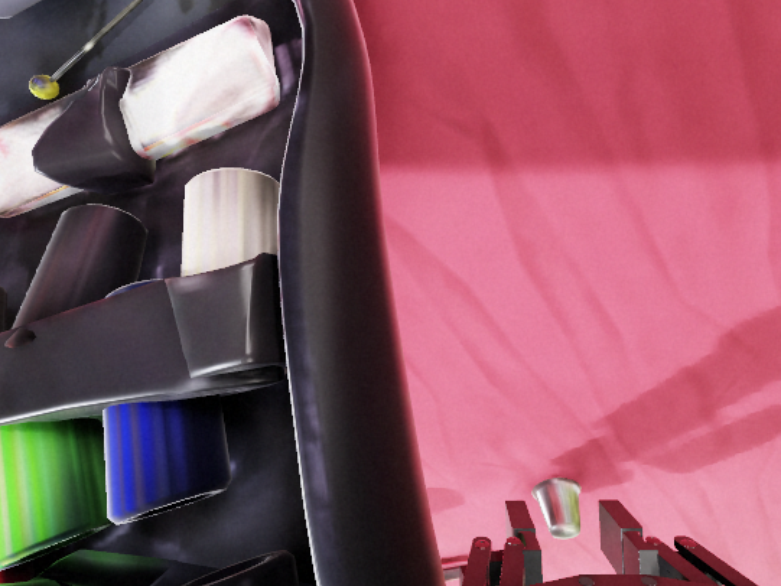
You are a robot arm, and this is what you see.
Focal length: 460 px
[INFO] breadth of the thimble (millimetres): 15
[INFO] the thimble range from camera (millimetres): 175
